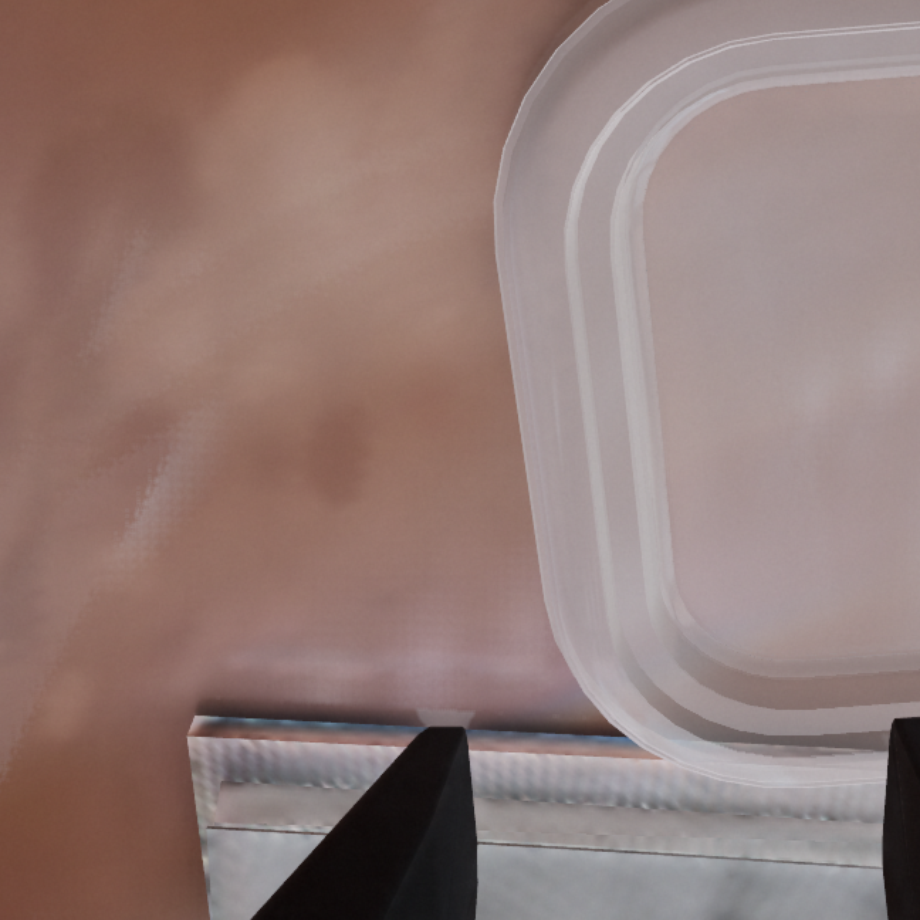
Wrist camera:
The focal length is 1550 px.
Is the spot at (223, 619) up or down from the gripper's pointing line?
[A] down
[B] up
[A]
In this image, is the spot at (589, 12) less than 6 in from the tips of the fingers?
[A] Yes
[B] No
[A]
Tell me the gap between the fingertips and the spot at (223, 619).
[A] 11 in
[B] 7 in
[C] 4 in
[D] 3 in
[C]
